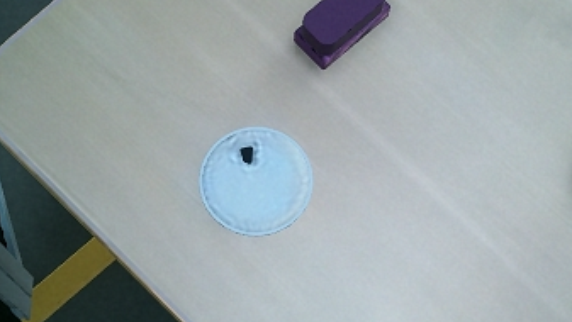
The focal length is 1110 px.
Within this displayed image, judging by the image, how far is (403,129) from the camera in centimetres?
76.3

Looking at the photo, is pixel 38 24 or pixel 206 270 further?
pixel 38 24

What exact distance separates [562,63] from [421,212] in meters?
0.152

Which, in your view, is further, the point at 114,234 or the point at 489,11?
the point at 489,11

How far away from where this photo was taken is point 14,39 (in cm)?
77.7

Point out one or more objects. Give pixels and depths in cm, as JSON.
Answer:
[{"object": "pale blue disc", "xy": [257, 180], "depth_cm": 74.8}, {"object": "purple block", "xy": [347, 12], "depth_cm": 75.3}]

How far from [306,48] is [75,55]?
0.159 metres

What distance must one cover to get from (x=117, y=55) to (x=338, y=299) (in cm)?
22.7

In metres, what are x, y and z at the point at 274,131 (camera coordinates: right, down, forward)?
(-0.008, -0.020, 0.759)

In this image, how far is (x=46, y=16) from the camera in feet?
2.568

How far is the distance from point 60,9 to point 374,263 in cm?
28.1

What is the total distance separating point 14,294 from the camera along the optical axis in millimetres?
1204

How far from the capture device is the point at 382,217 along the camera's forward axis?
744 millimetres

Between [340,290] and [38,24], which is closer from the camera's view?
[340,290]

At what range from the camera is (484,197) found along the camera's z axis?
0.750m

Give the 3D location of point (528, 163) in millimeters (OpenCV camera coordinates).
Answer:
(166, 2, 758)

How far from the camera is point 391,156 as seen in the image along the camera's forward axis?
75.7 centimetres

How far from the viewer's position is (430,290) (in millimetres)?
730
